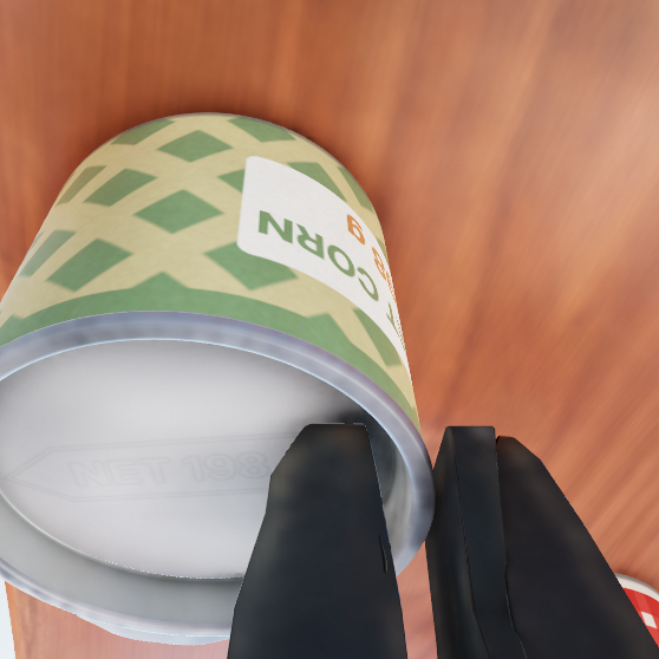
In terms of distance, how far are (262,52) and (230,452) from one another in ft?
0.202

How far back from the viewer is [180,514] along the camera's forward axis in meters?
0.105

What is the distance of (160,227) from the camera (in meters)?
0.086

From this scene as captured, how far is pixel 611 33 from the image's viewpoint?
0.354 ft

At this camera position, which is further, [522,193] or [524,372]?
[524,372]

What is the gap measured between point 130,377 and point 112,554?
0.131 feet

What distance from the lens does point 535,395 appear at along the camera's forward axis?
161 millimetres

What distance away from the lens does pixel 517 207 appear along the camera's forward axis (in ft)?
0.420

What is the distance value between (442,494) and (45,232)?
6.6 centimetres

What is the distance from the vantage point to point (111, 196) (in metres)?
0.095

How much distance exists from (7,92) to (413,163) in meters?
0.069

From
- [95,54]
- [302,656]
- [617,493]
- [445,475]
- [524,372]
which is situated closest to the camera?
[302,656]

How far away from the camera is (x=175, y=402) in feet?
0.294

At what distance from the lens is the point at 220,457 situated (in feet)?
0.318

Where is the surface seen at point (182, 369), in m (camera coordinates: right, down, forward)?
(-0.018, 0.005, 0.086)

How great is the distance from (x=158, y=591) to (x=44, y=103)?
0.082 m

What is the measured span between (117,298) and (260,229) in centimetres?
2.2

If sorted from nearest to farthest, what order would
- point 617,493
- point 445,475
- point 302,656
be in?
point 302,656 < point 445,475 < point 617,493

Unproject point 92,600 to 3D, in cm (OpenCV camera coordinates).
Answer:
(-3.6, 4.2, 10.9)

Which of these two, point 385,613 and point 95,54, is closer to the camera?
point 385,613

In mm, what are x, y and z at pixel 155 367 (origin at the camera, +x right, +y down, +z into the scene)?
(-21, 5, 86)

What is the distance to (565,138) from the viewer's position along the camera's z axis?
4.70 inches

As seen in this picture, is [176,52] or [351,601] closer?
[351,601]
